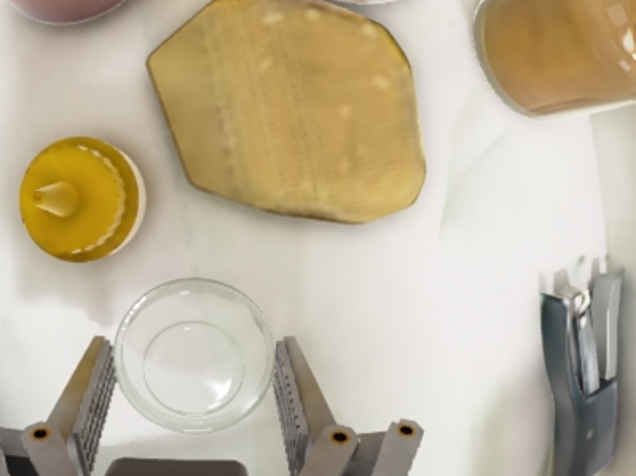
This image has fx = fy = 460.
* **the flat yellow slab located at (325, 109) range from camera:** 7.9 inches
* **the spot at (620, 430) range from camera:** 9.7 inches
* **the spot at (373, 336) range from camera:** 8.8 inches
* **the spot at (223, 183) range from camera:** 7.6 inches
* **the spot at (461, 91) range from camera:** 8.9 inches
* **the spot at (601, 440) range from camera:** 9.6 inches
